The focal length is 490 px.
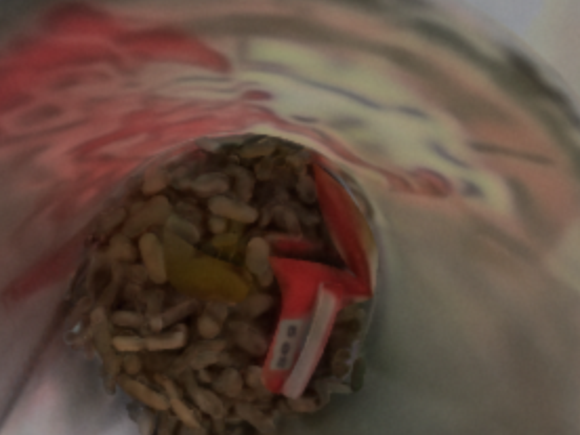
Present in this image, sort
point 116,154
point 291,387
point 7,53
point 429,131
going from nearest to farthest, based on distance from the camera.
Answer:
point 7,53
point 429,131
point 116,154
point 291,387

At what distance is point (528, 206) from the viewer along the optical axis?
0.414 ft

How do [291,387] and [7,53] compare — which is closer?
[7,53]

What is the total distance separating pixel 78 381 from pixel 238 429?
0.338 ft

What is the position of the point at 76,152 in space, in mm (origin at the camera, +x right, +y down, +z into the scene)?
(-79, -26, 170)

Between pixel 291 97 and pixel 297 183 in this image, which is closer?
pixel 291 97

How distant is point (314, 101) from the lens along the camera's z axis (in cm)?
16.7

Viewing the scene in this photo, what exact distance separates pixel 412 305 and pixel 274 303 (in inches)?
3.02

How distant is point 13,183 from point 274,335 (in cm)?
16.7

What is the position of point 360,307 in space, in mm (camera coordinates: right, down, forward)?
(43, 54, 288)

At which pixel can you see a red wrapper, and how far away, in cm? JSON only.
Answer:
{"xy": [328, 284], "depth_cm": 24.9}

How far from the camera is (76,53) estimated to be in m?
0.101

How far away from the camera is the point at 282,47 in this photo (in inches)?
4.63

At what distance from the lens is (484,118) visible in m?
0.110

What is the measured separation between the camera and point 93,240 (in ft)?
0.855

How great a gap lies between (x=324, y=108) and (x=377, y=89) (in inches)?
1.65

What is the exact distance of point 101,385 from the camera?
0.246m

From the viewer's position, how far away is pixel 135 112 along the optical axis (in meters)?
0.165
